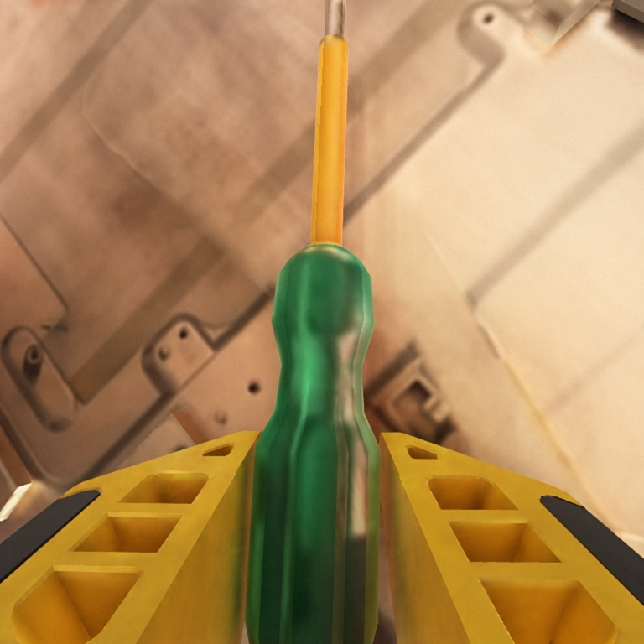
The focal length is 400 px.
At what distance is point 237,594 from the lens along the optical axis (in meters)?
0.073

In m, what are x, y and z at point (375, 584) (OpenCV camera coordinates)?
(0.010, 0.049, 0.074)

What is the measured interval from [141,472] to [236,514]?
0.018m

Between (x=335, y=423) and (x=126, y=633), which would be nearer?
(x=126, y=633)

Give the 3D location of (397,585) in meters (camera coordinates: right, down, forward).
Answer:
(0.014, 0.048, 0.073)

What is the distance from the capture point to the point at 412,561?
60 millimetres

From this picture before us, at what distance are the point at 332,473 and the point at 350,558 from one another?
1.6 centimetres

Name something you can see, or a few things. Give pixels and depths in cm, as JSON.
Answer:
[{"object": "green-handled screwdriver", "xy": [317, 327], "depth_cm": 7.7}]

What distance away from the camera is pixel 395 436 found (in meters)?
0.085

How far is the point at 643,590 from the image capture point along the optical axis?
0.141ft

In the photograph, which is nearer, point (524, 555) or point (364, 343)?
point (524, 555)

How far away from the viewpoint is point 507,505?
0.061 metres

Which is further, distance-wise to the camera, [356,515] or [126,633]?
[356,515]

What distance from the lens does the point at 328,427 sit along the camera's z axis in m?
0.074

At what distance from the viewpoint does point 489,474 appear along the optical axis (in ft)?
0.224

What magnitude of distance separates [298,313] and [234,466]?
3.1 centimetres

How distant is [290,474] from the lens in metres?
0.072

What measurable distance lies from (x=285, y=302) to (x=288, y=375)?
0.58 inches
